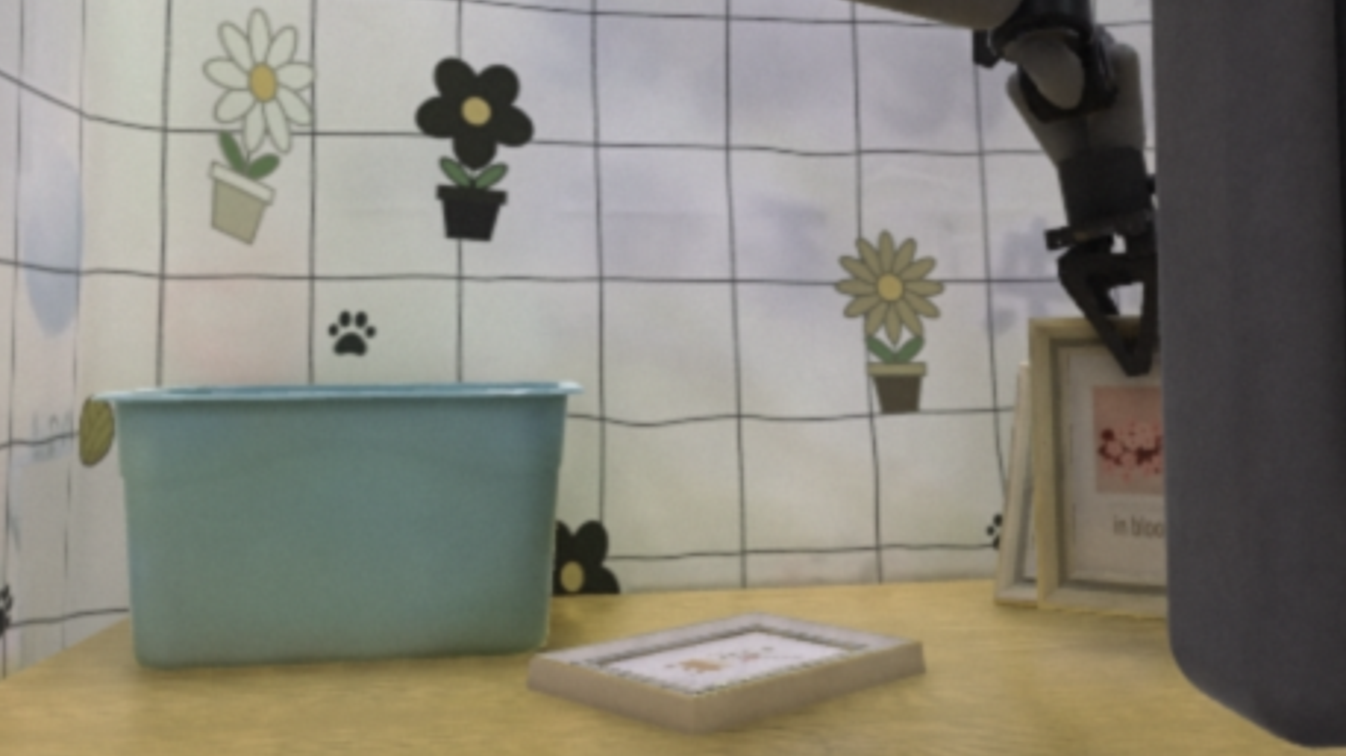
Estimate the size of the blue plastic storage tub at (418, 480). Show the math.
Real size ≈ 27.1 cm
Edge pixels: (124, 529), (555, 522)
Apparent size = √((555 − 124)² + (529 − 522)²) = 431 px
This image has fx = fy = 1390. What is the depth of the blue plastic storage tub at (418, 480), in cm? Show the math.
Distance = focal length × real size / apparent size = 1390 × 27.1 / 431 = 87.4 cm
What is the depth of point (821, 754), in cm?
68.8
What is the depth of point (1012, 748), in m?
0.695
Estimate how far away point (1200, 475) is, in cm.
44.4
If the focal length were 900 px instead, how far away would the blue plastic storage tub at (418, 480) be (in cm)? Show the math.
Distance = focal length × real size / apparent size = 900 × 27.1 / 431 = 56.6 cm
